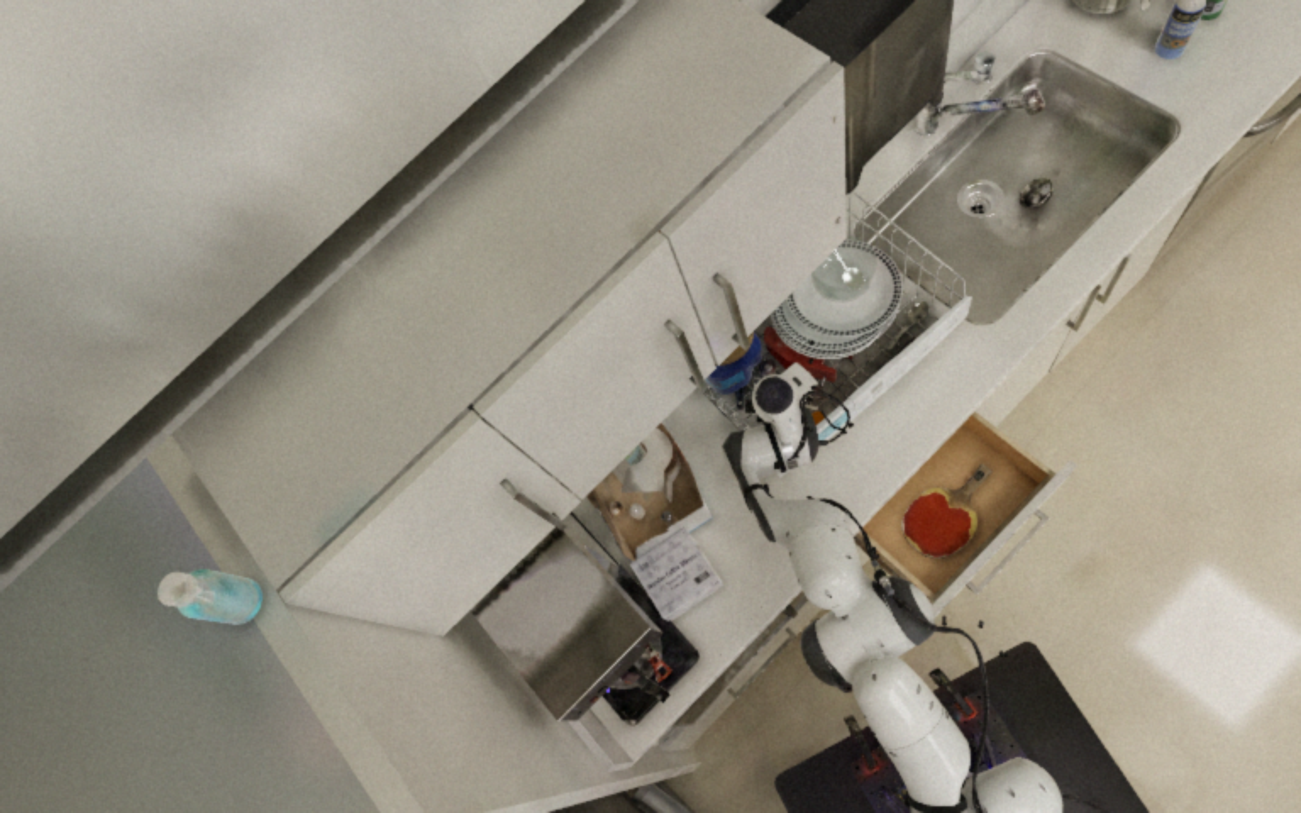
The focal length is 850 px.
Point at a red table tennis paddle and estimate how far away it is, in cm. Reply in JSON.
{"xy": [939, 527], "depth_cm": 196.3}
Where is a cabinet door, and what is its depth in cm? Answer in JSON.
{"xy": [739, 265], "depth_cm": 133.5}
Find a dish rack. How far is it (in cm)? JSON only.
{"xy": [908, 359], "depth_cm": 184.8}
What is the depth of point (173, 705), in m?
1.058
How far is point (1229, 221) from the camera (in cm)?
276.6
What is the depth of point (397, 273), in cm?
121.0
